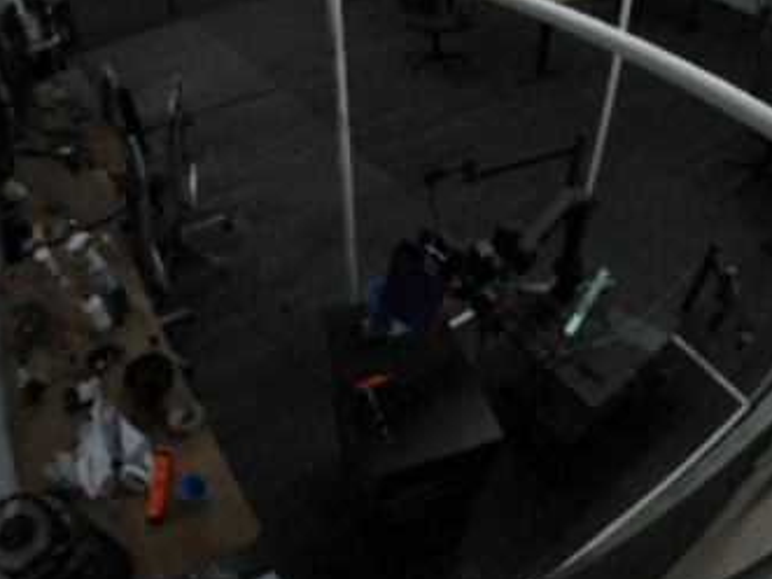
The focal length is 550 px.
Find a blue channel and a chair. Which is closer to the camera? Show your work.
Blue channel: at (402, 302), depth ≈ 105.2 cm
Chair: at (176, 166), depth ≈ 258.7 cm
Depths: 105.2 < 258.7
Answer: blue channel
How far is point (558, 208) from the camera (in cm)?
116.4
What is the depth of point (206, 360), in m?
2.568
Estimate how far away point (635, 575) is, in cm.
159.6
